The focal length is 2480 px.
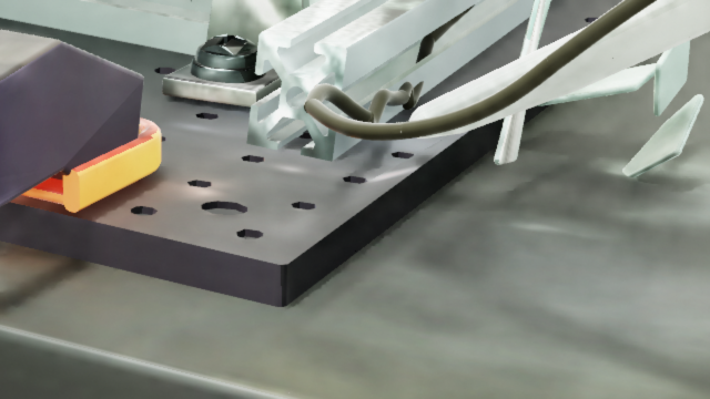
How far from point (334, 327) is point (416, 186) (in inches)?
2.80

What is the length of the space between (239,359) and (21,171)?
0.061 metres

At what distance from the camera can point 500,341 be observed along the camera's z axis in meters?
0.499

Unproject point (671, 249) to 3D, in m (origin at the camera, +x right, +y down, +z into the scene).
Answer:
(0.070, 0.011, 0.550)

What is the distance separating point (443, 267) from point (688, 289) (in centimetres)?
5.3

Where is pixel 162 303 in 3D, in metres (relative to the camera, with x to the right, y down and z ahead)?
(-0.040, 0.021, 0.509)

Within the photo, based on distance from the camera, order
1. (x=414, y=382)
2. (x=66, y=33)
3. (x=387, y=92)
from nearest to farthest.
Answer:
1. (x=414, y=382)
2. (x=387, y=92)
3. (x=66, y=33)

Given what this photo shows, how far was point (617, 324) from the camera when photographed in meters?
0.510

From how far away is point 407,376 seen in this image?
0.482m

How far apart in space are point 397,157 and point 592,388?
106 millimetres

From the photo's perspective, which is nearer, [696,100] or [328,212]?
[328,212]

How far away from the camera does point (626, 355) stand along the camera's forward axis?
1.628 feet

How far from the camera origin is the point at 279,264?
1.664 feet

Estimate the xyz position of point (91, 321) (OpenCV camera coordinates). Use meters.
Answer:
(-0.053, 0.025, 0.499)

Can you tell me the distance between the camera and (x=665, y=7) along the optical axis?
1.744ft

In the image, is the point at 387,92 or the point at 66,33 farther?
the point at 66,33

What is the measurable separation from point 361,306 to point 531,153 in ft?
0.348

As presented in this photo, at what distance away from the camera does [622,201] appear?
1.892 feet

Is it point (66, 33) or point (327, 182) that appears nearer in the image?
point (327, 182)

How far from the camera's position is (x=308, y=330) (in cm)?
50.0

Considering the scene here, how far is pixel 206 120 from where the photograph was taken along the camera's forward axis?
586mm

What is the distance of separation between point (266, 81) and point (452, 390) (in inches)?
5.61

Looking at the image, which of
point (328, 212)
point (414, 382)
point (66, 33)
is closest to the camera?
point (414, 382)
